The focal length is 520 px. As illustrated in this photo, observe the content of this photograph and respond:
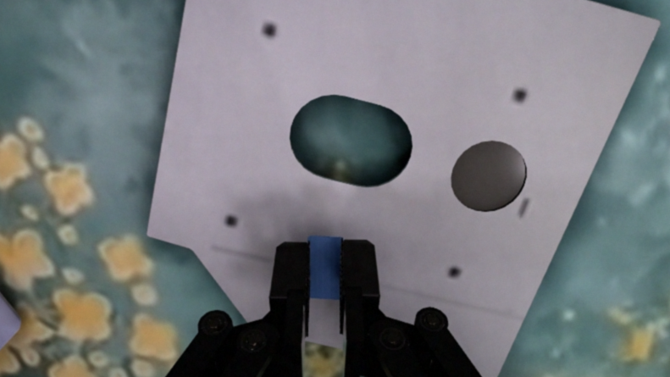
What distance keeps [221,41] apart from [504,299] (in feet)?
0.392

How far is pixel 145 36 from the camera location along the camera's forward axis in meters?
0.155

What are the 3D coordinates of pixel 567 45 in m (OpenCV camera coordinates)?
(0.064, -0.040, 0.143)

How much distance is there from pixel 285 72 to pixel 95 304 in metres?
0.113

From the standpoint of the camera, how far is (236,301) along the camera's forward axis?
17.2 centimetres

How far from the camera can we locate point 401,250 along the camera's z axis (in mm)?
165

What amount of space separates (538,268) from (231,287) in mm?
99

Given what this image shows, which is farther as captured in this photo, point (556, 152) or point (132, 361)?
point (132, 361)

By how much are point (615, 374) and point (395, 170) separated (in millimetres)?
118

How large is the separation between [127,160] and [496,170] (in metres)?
0.117

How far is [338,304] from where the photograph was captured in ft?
0.565

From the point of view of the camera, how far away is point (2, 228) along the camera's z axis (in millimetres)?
178

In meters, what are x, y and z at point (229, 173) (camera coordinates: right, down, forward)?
(-0.032, -0.005, 0.156)

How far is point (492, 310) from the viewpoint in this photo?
0.567ft

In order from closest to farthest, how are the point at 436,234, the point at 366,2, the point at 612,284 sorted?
1. the point at 366,2
2. the point at 436,234
3. the point at 612,284

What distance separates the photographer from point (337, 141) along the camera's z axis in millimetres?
166

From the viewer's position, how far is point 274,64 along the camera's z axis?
0.474 feet

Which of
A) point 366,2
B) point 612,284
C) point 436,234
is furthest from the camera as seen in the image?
point 612,284

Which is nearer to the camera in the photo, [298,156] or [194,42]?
[194,42]

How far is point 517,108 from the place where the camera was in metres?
0.149

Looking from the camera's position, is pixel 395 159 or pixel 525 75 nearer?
pixel 525 75

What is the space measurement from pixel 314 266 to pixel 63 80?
0.318 feet

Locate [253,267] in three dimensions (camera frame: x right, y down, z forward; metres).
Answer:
(-0.026, 0.025, 0.167)
